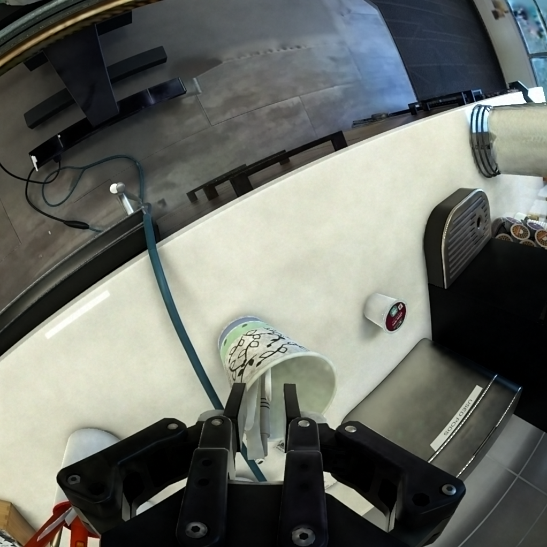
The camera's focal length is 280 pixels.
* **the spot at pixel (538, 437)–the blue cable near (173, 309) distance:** 74 centimeters
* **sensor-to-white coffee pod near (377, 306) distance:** 34 centimeters
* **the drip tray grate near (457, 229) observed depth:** 36 centimeters
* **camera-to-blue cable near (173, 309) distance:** 22 centimeters
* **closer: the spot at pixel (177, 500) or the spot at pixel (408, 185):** the spot at pixel (177, 500)
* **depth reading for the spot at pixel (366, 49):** 119 centimeters
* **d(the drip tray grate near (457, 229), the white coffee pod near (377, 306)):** 19 centimeters
